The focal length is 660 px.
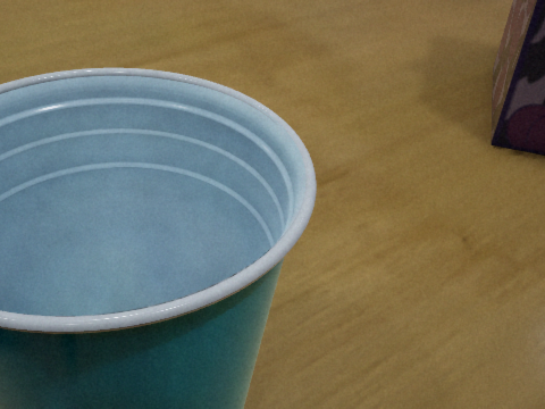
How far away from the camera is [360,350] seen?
0.26 metres

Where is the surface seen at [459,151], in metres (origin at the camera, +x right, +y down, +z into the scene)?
(0.107, -0.030, 0.382)

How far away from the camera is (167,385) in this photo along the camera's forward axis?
0.450 feet

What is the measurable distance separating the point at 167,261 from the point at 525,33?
0.24 meters

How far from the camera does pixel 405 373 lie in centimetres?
25.4

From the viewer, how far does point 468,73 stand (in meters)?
0.46

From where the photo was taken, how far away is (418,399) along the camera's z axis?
245 millimetres

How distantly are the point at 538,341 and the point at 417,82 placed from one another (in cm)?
22.4

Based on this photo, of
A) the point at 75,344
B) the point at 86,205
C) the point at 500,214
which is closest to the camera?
the point at 75,344

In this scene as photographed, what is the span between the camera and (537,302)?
0.950ft

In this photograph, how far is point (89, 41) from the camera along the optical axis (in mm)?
465

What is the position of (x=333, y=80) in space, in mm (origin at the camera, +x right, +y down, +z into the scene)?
(41, -83, 442)

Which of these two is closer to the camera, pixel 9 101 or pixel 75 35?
pixel 9 101

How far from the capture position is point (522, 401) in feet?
0.81

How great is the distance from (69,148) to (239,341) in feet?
0.27

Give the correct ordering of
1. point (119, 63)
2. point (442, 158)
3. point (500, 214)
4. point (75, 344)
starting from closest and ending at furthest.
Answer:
point (75, 344) < point (500, 214) < point (442, 158) < point (119, 63)

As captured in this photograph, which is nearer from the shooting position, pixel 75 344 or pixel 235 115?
pixel 75 344

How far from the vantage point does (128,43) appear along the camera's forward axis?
0.47m

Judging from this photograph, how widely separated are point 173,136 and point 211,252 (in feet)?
0.12

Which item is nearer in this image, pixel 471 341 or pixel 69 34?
pixel 471 341

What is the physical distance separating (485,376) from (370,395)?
0.154 feet

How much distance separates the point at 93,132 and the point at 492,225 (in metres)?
0.22

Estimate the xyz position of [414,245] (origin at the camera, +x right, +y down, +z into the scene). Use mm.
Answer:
(67, 20, 314)
